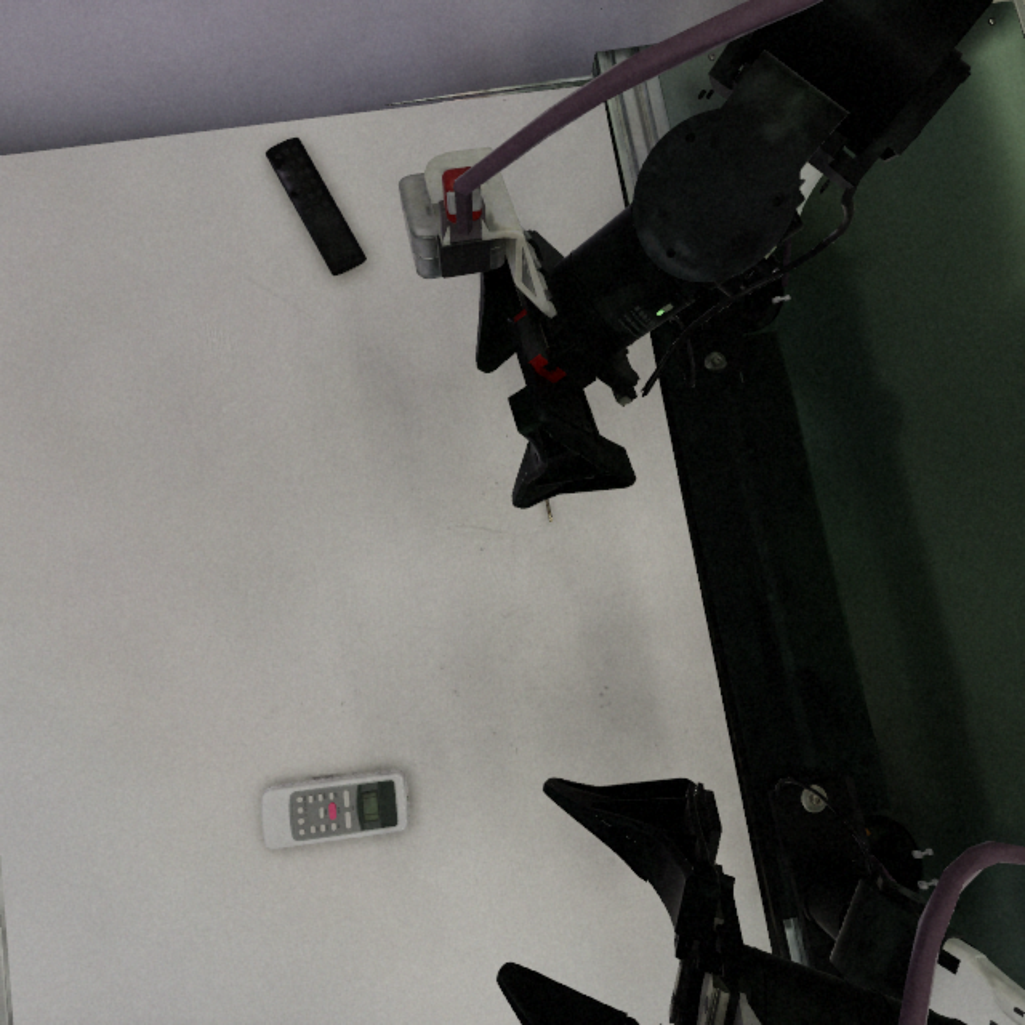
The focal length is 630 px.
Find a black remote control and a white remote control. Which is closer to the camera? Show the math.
Black remote control: at (303, 192), depth ≈ 65.7 cm
White remote control: at (284, 815), depth ≈ 58.2 cm
Compare the depths: 58.2 < 65.7
Answer: white remote control
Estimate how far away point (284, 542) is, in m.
0.628
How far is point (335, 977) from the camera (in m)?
0.583
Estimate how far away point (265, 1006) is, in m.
0.577
